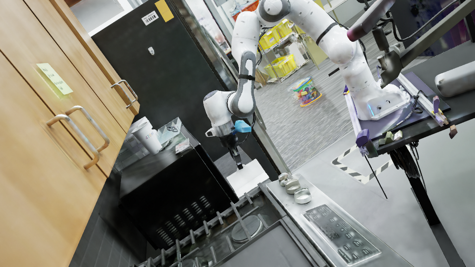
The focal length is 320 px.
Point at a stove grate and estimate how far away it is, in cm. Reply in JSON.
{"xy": [182, 243], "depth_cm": 111.0}
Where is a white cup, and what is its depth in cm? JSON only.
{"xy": [146, 138], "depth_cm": 137.8}
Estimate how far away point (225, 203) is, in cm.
126.2
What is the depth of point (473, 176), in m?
1.866
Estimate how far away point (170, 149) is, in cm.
133.8
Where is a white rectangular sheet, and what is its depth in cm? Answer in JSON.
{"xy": [254, 172], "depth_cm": 141.8}
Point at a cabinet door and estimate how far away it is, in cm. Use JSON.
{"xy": [48, 19], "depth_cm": 99.2}
